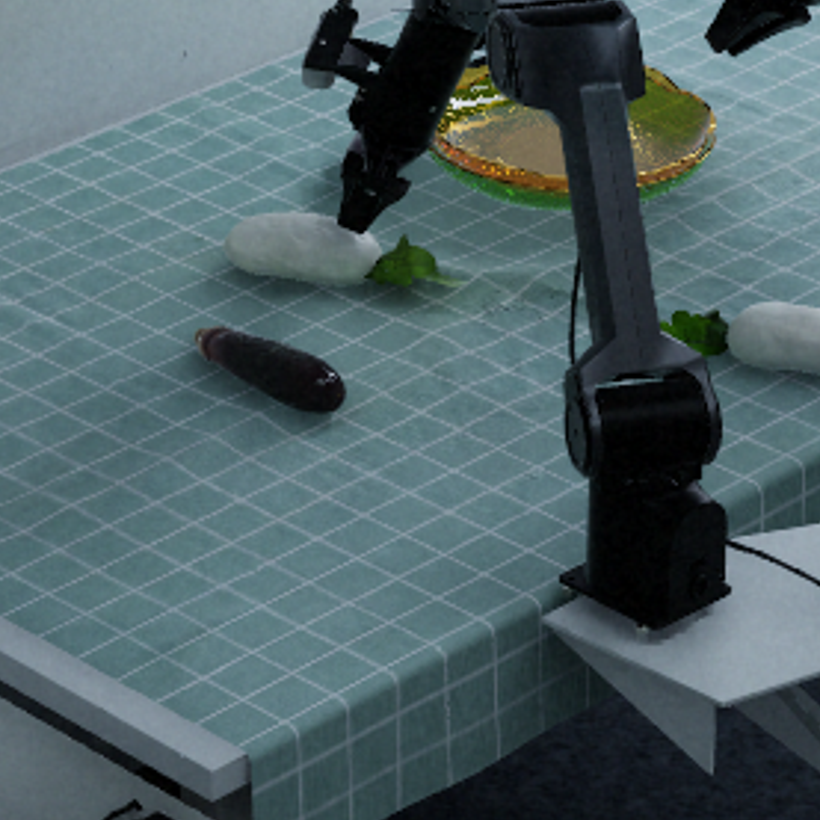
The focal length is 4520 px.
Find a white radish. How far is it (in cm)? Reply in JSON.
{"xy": [297, 241], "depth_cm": 358.1}
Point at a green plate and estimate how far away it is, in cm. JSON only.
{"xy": [540, 193], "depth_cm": 366.4}
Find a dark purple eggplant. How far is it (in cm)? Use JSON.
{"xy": [253, 356], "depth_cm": 342.2}
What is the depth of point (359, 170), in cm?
351.0
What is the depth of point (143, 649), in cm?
310.8
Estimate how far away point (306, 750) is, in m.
3.025
